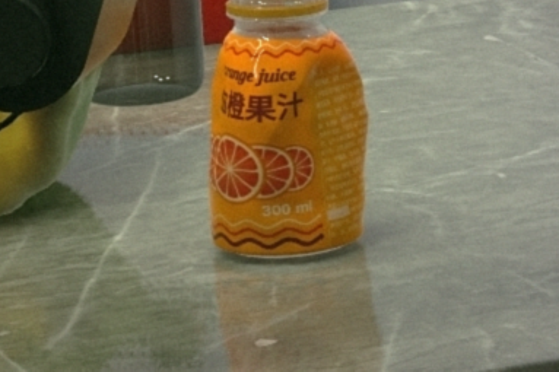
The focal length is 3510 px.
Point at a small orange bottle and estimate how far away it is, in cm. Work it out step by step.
Location: (269, 197)
Edge pixels: (211, 107), (367, 113)
Span in the image = √((367 - 211)² + (113 - 107)²) = 156 px
Actual span ≈ 6.3 cm
Depth = focal length × actual span / span in the image = 3510 × 6.3 / 156 = 141.8 cm
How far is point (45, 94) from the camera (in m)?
1.214
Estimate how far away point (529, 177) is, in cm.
152.7
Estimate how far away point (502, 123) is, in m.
1.637
